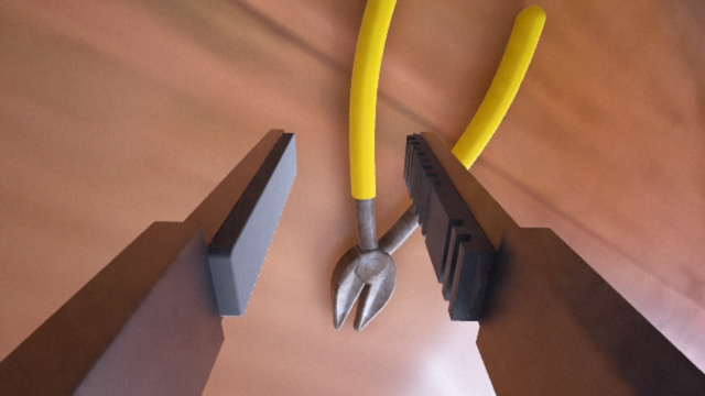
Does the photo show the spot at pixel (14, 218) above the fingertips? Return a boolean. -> False.
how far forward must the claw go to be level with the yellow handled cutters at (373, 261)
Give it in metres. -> 0.036 m.
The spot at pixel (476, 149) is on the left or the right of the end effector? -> Right.
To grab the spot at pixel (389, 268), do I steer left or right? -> Right.
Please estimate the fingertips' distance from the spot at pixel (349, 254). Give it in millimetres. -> 74 mm.
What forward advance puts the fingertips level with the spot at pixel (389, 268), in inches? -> 1.5 in.
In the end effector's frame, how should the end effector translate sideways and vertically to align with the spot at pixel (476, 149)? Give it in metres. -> Right 0.055 m, down 0.017 m.
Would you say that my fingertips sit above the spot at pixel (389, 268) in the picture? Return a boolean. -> True.
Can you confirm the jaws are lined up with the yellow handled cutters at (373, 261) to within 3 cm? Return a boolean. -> False
